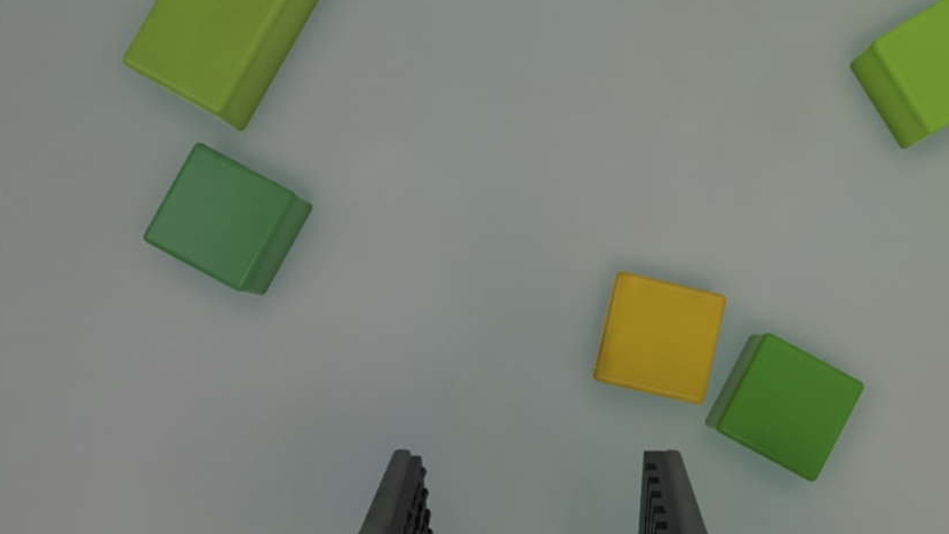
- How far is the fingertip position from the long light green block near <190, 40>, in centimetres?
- 14.5 cm
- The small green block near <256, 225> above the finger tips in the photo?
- Yes
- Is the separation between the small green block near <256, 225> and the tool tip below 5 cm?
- No
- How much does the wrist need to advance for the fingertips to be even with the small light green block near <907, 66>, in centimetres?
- 8.1 cm
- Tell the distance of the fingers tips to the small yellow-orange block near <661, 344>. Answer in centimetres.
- 5.5 cm
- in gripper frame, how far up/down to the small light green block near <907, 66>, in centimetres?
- Up: 7.3 cm
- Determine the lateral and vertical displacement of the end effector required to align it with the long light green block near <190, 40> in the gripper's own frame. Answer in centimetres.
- Left: 9.0 cm / up: 7.9 cm
